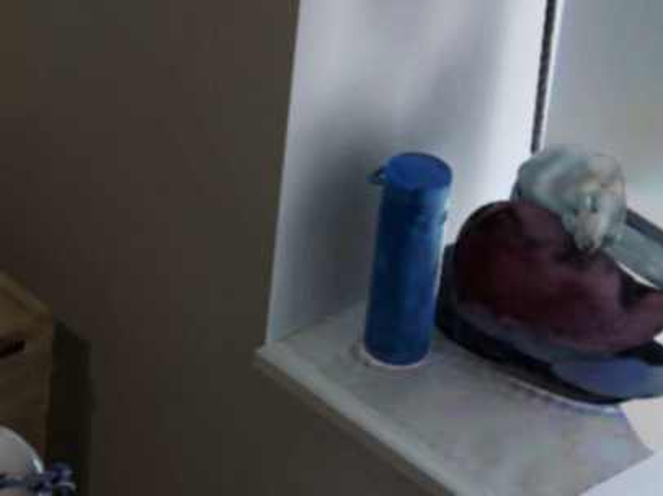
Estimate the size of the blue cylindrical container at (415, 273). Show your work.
Actual size ≈ 22.9 cm
Edge pixels: (404, 365), (410, 151)
Size in the image = √((410 - 404)² + (365 - 151)²) = 214 px
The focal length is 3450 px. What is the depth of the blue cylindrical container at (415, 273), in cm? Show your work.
Distance from the camera = focal length × actual size / size in the image = 3450 × 22.9 / 214 = 369.2 cm
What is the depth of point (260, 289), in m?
3.51
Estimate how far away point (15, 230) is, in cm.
379.5
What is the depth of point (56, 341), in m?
3.81
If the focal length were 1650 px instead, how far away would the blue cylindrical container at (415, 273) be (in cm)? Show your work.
Distance from the camera = focal length × actual size / size in the image = 1650 × 22.9 / 214 = 176.6 cm
